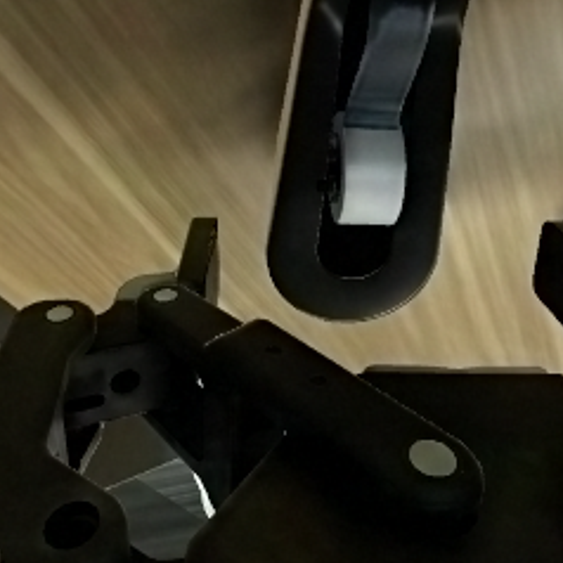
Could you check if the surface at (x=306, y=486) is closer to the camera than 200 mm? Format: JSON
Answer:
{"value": true}
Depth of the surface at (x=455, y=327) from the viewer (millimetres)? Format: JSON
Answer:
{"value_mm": 379}
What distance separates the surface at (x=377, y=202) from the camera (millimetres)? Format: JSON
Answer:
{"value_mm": 195}
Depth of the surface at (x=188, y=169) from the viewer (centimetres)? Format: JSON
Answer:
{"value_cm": 26.9}
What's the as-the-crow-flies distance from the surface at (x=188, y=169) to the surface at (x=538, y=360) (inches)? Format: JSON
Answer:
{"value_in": 10.8}
